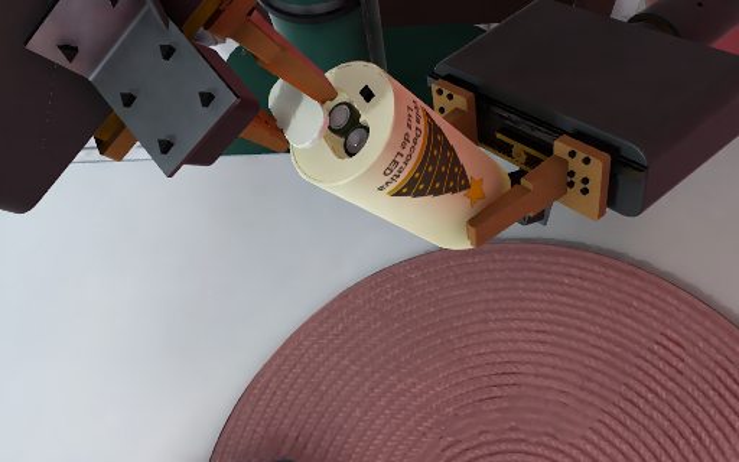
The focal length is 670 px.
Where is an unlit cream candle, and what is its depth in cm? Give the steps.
Location: (436, 195)
Edges: (376, 214), (430, 106)
Span in pixels = sqrt((430 - 376)^2 + (214 - 106)^2) = 121 px
True span ≈ 5.0 cm
Depth = focal length * true span / span in pixels = 670 * 5.0 / 121 = 27.7 cm
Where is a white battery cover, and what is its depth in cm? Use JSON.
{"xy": [292, 110], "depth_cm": 24.5}
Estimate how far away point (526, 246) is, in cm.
43.1
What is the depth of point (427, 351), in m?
0.413
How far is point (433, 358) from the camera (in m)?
0.411
